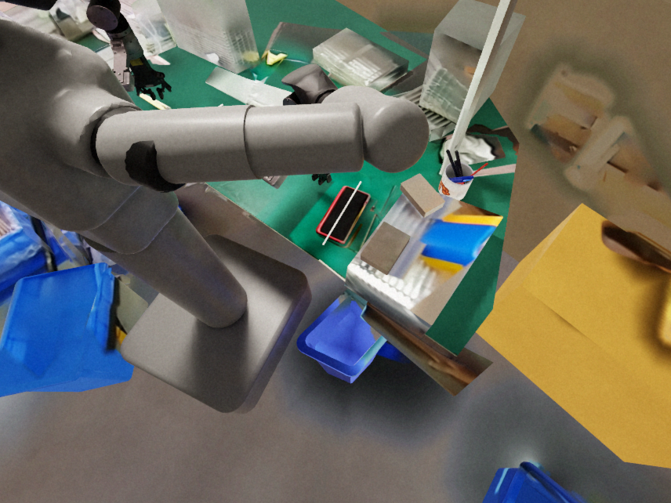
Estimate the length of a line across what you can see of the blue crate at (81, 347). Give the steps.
True span ≈ 42.6 cm
Edge pixels: (61, 270), (69, 391)
Apparent span = sqrt((69 - 61)^2 + (391 - 270)^2) = 121 px
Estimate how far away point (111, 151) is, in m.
0.39
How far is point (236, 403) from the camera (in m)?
1.11
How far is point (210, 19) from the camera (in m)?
1.07
